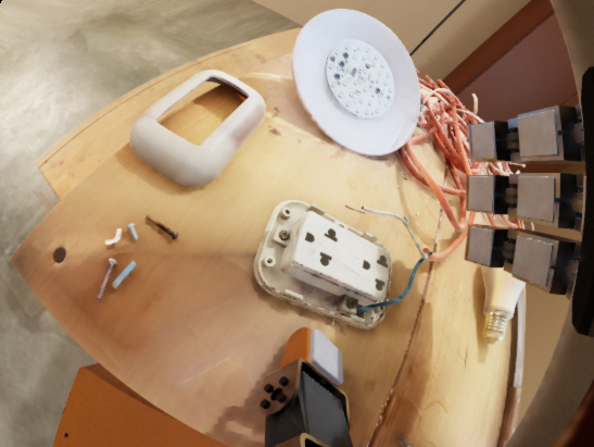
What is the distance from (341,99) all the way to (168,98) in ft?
0.48

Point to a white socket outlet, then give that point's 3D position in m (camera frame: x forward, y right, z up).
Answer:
(305, 243), at (0.144, 0.005, -0.011)

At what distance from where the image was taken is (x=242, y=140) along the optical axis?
0.558 ft

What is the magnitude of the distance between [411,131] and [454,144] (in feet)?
0.50

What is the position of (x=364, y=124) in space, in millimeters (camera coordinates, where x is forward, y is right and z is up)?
(236, 63, 95)

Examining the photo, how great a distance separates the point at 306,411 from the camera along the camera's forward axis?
7.5 cm

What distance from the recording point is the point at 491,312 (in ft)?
0.68

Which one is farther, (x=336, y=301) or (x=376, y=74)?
(x=376, y=74)

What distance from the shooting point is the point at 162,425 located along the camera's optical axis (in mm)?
356

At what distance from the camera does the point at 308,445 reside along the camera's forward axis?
2.39 inches

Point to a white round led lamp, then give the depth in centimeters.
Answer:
(357,83), 22.2 centimeters

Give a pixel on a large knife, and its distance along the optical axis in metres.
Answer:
(513, 390), 0.188 metres

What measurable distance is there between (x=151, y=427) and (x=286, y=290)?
0.49m

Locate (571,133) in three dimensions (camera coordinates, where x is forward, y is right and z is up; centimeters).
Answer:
(8.2, 14.9, 5.1)

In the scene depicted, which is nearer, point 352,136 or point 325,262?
point 325,262

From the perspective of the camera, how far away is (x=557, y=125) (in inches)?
3.44

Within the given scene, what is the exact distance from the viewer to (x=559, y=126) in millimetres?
86

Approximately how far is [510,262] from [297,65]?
0.735 ft

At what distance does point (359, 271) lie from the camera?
151 mm

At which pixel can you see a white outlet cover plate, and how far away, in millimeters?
[168, 159], 136 millimeters
